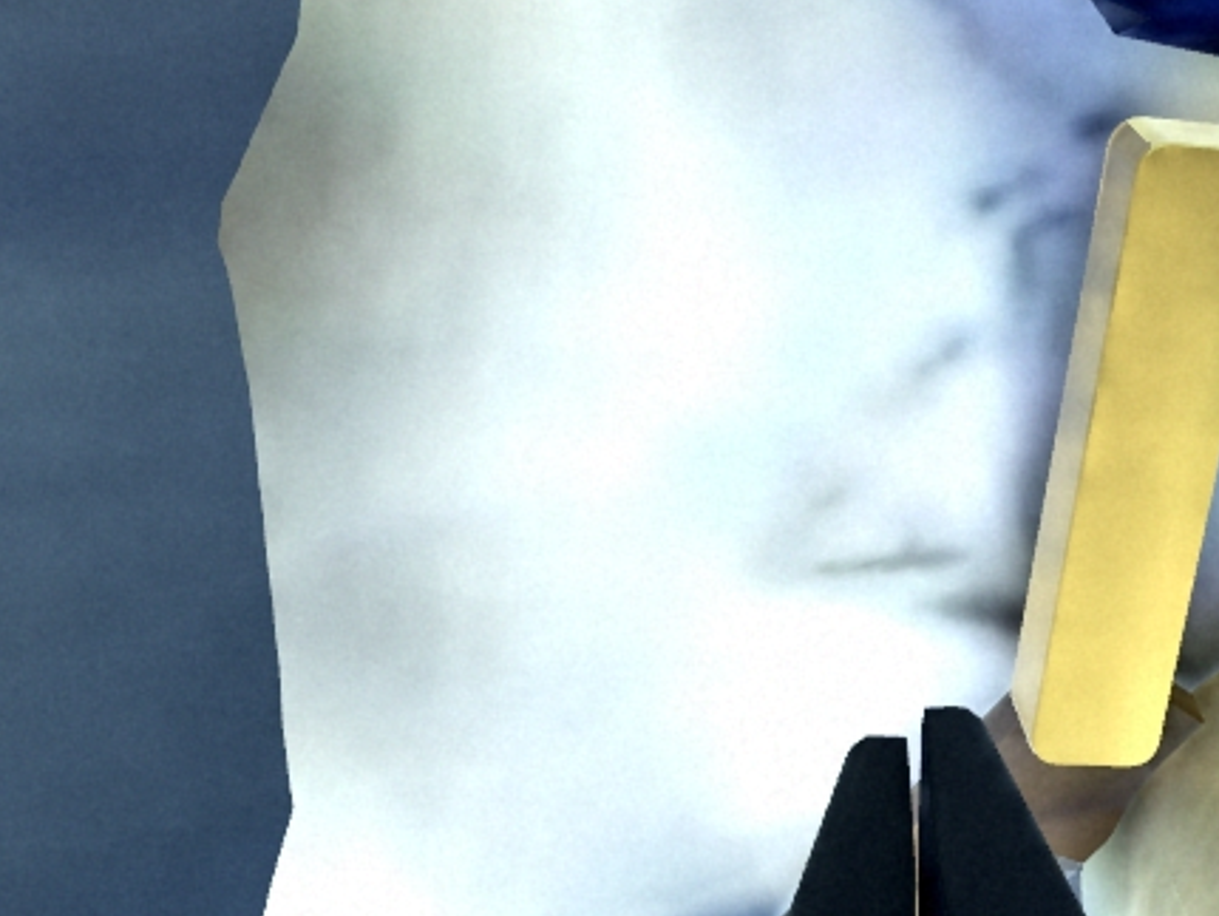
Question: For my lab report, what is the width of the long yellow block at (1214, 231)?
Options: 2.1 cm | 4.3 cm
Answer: 2.1 cm

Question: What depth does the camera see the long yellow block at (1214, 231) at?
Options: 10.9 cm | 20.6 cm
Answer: 20.6 cm

